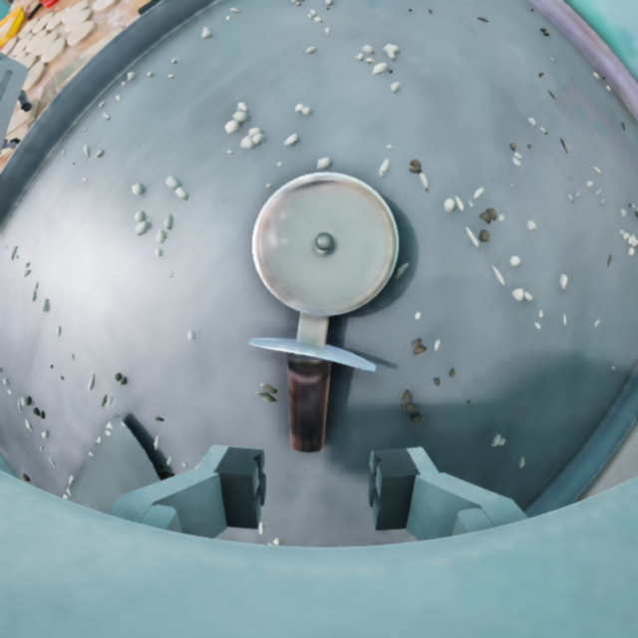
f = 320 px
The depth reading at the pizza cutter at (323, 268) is 13.2 cm.
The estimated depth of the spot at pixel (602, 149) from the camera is 14.0 cm.
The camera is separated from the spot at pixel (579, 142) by 13.9 cm.
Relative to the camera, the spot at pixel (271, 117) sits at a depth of 13.7 cm.
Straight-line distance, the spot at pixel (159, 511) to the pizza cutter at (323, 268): 10.7 cm.
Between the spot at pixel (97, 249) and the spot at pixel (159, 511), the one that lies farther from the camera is the spot at pixel (97, 249).
